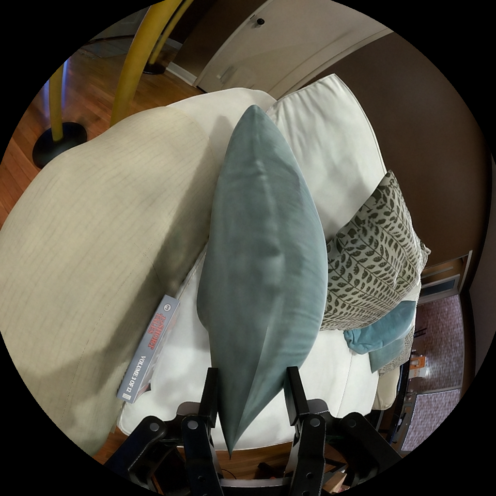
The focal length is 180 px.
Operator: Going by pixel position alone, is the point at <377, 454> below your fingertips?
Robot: Yes
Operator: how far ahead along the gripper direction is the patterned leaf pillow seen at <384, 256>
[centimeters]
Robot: 19.7 cm
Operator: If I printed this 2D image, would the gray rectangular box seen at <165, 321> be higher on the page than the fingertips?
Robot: Yes
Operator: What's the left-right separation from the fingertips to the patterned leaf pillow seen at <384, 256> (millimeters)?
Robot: 268 mm right
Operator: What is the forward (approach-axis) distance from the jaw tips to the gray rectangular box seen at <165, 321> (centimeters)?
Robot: 10.7 cm
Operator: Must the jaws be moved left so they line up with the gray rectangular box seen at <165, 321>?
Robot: Yes
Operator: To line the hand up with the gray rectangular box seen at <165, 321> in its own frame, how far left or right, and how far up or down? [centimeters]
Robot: 11.6 cm left, then 4.4 cm down
